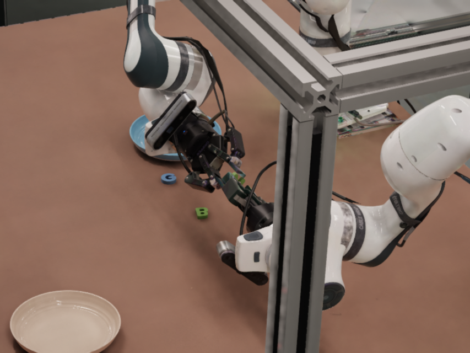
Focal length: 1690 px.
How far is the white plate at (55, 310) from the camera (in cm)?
304.2
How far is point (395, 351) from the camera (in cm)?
305.6
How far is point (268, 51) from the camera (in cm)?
151.8
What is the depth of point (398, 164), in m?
2.61
